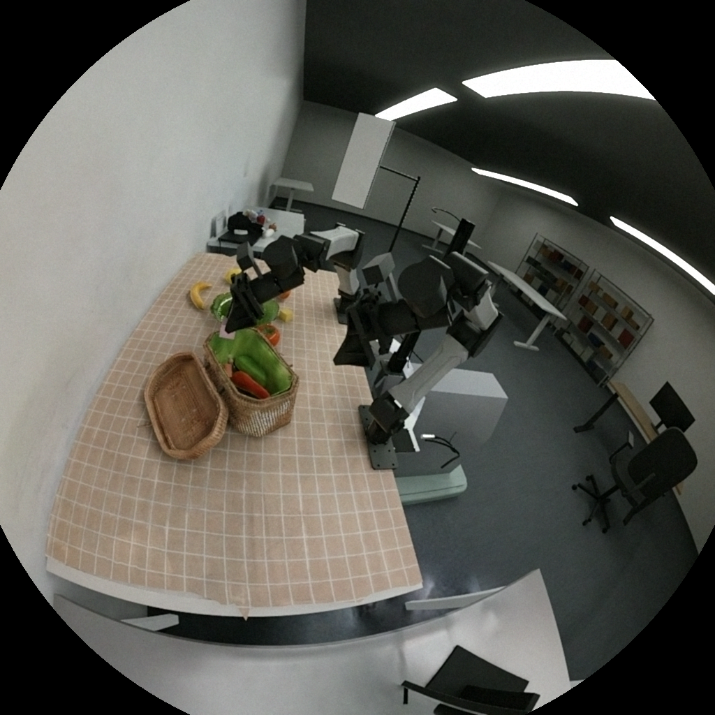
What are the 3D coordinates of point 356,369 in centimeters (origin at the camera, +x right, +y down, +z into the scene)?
(-0.3, 3.7, 87.4)

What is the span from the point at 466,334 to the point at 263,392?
48.8 cm

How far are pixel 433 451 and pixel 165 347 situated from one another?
1134 mm

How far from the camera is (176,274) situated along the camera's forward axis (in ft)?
3.18

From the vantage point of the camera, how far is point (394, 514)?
53.3cm

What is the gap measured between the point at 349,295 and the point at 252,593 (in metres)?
0.95

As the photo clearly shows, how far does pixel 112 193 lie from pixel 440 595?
1952mm

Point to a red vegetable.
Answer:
(236, 378)

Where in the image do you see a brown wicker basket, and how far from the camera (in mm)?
[192,408], 510 mm

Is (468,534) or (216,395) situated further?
(468,534)

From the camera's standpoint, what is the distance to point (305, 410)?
2.242 feet

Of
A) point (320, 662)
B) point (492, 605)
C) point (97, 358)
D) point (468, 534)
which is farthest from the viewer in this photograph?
point (468, 534)

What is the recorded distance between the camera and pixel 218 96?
0.69m

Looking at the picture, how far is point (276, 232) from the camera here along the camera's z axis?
175.9cm

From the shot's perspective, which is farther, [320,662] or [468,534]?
[468,534]

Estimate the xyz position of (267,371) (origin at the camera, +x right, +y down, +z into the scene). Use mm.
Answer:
(-229, 36, 661)

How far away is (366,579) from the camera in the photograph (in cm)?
40.4

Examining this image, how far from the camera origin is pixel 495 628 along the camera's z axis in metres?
0.34

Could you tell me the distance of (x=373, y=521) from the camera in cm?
50.8
